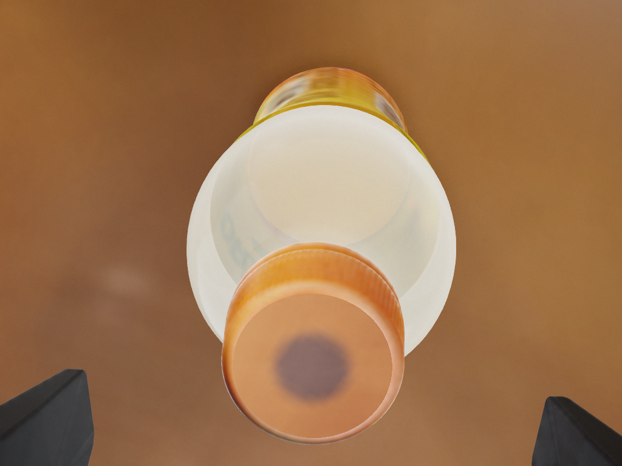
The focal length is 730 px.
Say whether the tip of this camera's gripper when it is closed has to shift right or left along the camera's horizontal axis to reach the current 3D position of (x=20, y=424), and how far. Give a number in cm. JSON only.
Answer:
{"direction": "left", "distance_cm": 3.5}

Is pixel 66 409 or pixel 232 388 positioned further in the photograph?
pixel 232 388

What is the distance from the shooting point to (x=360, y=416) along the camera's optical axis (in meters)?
0.122

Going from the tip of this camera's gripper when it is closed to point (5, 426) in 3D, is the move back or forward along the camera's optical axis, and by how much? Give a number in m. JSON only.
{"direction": "back", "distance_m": 0.026}

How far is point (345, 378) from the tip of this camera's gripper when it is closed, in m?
0.011

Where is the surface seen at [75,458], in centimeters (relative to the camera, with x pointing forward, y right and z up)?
(10.6, -3.4, -3.3)

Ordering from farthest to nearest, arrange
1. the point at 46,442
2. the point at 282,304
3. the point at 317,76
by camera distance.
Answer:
the point at 317,76
the point at 282,304
the point at 46,442

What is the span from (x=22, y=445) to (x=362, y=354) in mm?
54

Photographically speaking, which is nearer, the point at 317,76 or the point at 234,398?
the point at 234,398

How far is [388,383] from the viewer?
0.120 m

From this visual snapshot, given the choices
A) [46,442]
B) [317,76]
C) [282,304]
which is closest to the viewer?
[46,442]

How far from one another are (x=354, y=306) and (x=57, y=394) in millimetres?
46

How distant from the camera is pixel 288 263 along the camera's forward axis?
0.406ft

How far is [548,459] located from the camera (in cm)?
10.5

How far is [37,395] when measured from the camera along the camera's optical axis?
95 mm

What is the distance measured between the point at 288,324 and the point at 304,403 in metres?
0.014

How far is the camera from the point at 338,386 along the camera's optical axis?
120 millimetres

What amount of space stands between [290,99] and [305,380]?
0.466 ft

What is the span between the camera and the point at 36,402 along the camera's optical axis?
0.093 metres

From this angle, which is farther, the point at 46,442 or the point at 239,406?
the point at 239,406

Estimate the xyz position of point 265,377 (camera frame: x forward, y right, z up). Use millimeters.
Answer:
(120, -8, -24)

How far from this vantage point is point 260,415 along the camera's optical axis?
122 millimetres

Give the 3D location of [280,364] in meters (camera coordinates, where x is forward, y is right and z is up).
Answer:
(0.120, -0.005, -0.022)

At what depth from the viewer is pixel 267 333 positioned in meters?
0.118

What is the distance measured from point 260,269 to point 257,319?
0.042 feet

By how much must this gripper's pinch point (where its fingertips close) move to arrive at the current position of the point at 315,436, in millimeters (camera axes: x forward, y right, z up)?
(12, 0, -7)
